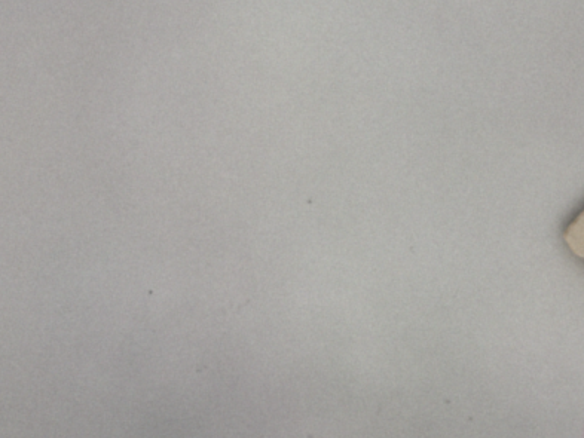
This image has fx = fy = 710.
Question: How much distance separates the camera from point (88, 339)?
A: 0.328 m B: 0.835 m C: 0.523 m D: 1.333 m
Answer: A

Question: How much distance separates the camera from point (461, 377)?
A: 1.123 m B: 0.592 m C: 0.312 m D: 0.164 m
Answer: C

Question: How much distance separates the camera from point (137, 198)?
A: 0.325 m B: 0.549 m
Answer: A

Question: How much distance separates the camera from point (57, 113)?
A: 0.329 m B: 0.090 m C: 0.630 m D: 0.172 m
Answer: A

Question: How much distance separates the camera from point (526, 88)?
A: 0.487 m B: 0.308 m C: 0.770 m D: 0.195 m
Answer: B

